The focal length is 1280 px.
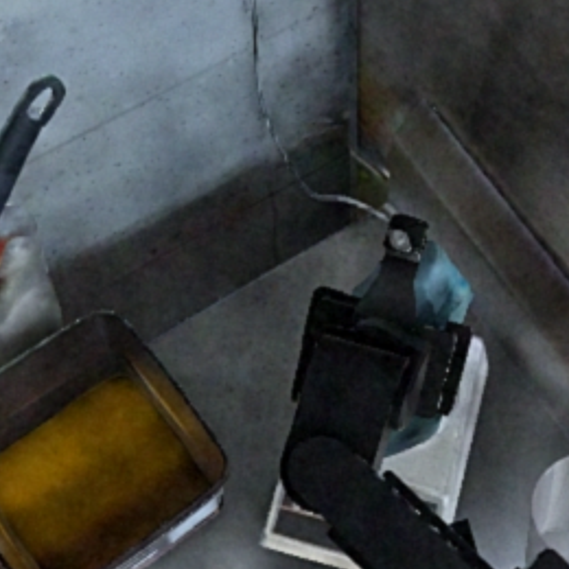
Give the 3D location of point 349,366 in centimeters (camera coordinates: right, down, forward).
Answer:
(4.1, 5.2, 81.0)

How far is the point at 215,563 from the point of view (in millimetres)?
1135

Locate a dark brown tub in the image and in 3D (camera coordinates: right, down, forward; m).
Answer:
(145,471), at (-0.124, 0.168, 1.156)

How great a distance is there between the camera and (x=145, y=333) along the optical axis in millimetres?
1716

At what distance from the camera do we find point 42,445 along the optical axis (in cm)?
117.2

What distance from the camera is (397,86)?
1.214 meters

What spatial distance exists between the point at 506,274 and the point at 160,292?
639 millimetres

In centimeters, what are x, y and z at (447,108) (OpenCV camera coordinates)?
(14.5, -15.5, 113.6)

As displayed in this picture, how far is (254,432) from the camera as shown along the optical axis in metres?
1.189

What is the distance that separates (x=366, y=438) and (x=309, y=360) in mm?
66

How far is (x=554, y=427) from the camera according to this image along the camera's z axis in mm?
1176

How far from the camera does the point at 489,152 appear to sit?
3.623ft

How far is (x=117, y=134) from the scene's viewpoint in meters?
1.333
